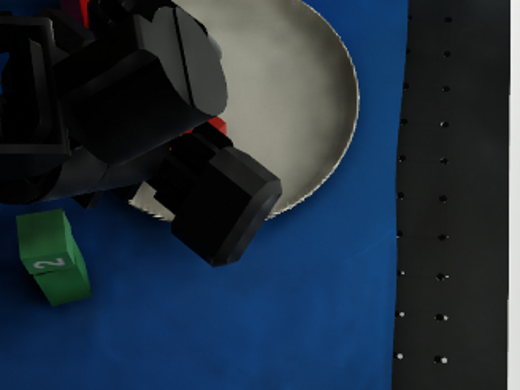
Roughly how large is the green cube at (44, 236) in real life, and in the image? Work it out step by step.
True size ≈ 3.7 cm
Endpoints: (40, 212), (50, 270)
Size in pixels = √((50 − 40)² + (270 − 212)²) = 59 px
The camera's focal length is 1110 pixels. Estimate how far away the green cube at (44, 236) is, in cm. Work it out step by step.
Distance = focal length × true size ÷ size in pixels = 1110 × 3.7 ÷ 59 = 69.6 cm
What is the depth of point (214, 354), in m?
0.73
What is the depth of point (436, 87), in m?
0.80
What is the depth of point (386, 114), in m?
0.79
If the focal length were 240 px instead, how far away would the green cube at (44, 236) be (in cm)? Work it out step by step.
Distance = focal length × true size ÷ size in pixels = 240 × 3.7 ÷ 59 = 15.1 cm
